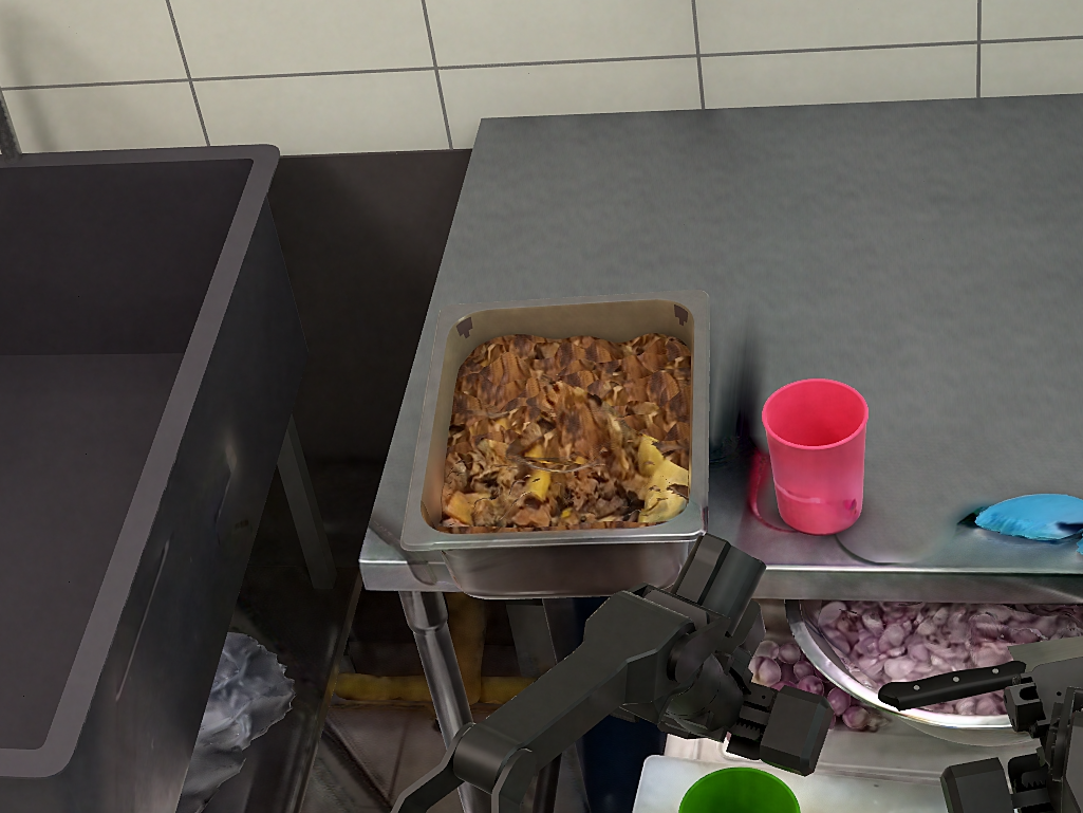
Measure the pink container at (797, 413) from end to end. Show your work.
Actual size ≈ 13.7 cm
Edges: (815, 378), (815, 535)
Apparent size = 535 - 378 = 157 px
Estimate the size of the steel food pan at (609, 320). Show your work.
Actual size ≈ 25.7 cm
Edges: (416, 444), (708, 444)
Apparent size = 708 - 416 = 292 px
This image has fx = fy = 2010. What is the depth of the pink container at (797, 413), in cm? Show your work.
Depth = focal length · actual size / apparent size = 2010 · 13.7 / 157 = 175.4 cm
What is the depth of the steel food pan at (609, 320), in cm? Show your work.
Depth = focal length · actual size / apparent size = 2010 · 25.7 / 292 = 176.9 cm
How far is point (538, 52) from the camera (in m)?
2.272
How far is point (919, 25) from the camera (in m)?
2.162
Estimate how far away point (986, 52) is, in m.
2.169
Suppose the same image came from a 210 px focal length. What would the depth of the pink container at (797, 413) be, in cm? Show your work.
Depth = focal length · actual size / apparent size = 210 · 13.7 / 157 = 18.3 cm
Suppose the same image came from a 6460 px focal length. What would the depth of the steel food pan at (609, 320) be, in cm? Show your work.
Depth = focal length · actual size / apparent size = 6460 · 25.7 / 292 = 568.6 cm
